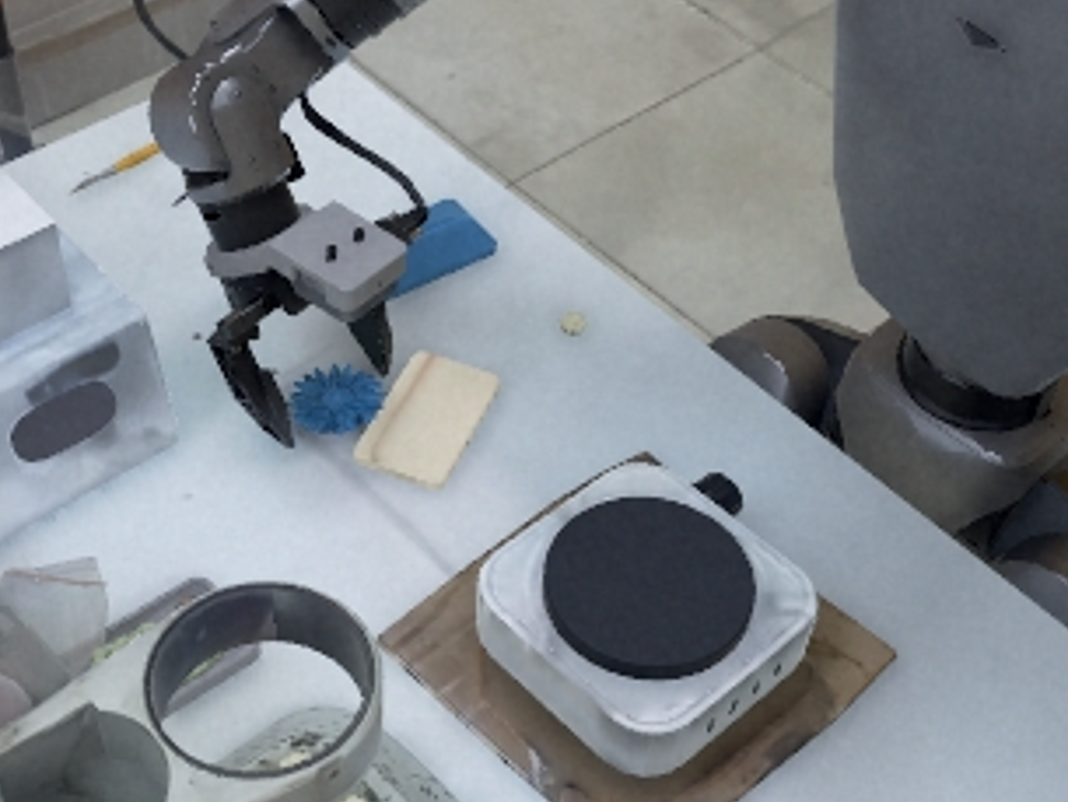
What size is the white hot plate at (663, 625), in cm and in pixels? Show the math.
Real size: about 13.9 cm
Opposite edges: (560, 506), (736, 717)
Size in pixels = sqrt((736 - 560)^2 + (717 - 506)^2) = 275 px
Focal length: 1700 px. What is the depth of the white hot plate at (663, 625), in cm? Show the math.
Distance from the camera = focal length * real size / size in pixels = 1700 * 13.9 / 275 = 85.9 cm
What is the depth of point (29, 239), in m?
0.857
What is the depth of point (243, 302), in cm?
91.2
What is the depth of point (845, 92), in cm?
85.3
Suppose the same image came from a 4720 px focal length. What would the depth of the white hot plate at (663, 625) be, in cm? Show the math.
Distance from the camera = focal length * real size / size in pixels = 4720 * 13.9 / 275 = 238.6 cm
